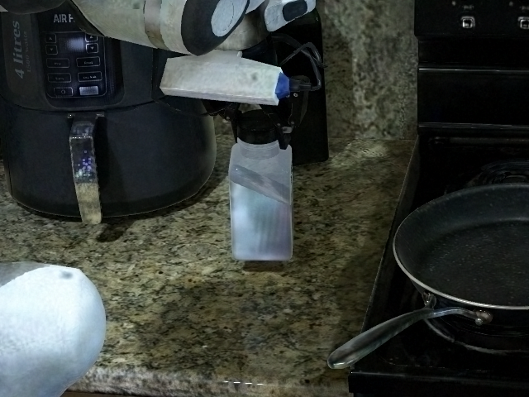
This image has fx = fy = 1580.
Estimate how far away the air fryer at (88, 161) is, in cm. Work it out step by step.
Physical size ≈ 24.8 cm
Edge pixels: (8, 160), (195, 163)
Apparent size = sqrt((195 - 8)^2 + (163 - 160)^2) = 187 px
Distance from the camera = focal length * physical size / apparent size = 1580 * 24.8 / 187 = 209.5 cm
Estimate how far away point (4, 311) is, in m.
1.299
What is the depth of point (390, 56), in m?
2.187
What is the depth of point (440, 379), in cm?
162.8
